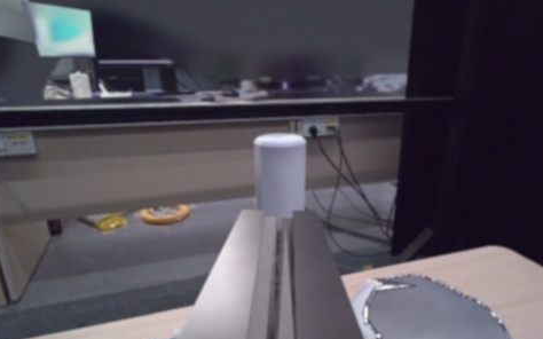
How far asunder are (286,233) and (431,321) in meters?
0.346

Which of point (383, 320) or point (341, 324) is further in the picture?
point (383, 320)

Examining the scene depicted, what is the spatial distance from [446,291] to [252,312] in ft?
1.124

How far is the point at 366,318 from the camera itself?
0.869 ft

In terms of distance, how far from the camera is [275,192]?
139 mm

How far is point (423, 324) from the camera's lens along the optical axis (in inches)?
13.53

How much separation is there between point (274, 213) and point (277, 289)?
0.091m

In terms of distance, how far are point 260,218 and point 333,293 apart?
0.024 meters

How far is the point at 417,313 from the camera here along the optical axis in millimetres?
346

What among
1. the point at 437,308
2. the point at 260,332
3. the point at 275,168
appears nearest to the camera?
the point at 260,332

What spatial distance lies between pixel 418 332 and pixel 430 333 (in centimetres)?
1.0

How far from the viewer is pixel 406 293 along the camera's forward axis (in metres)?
0.343

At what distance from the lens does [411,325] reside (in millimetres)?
346

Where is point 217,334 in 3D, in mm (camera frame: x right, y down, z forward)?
(-6, 17, 37)

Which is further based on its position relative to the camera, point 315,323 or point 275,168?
point 275,168

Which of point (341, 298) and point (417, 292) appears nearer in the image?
point (341, 298)

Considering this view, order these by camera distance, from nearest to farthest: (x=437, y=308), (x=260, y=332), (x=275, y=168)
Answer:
(x=260, y=332)
(x=275, y=168)
(x=437, y=308)

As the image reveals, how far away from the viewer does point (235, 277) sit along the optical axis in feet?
0.154

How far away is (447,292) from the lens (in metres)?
0.327

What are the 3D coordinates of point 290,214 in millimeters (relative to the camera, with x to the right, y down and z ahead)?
(7, 18, 142)

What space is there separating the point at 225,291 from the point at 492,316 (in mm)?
332

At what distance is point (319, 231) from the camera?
6.0cm

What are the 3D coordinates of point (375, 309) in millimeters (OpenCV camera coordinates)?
(100, 135, 343)
